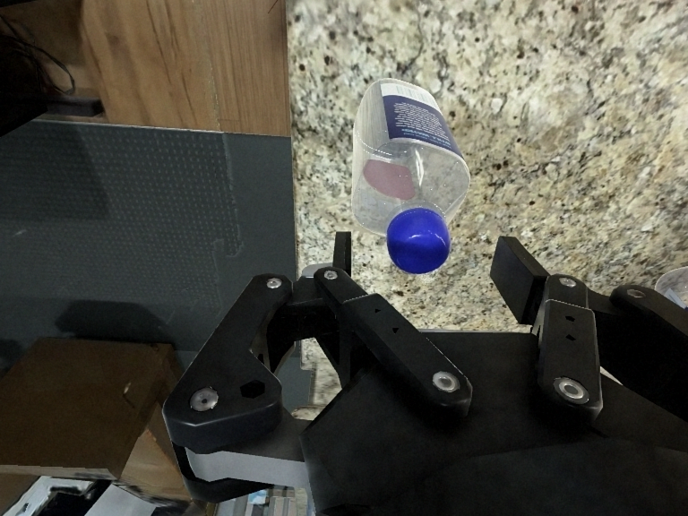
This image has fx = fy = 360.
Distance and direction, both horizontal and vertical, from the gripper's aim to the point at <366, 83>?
Left: 22 millimetres, up: 68 millimetres.
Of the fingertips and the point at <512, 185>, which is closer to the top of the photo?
The point at <512, 185>.
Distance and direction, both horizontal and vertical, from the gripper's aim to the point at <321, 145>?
Left: 63 millimetres, up: 17 millimetres.
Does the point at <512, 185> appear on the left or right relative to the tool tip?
Right.
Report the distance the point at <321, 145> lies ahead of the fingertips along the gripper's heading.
182 millimetres.
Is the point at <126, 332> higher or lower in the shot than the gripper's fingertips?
Lower.
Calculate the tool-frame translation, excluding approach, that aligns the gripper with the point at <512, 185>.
Right: 124 millimetres, down: 22 millimetres.
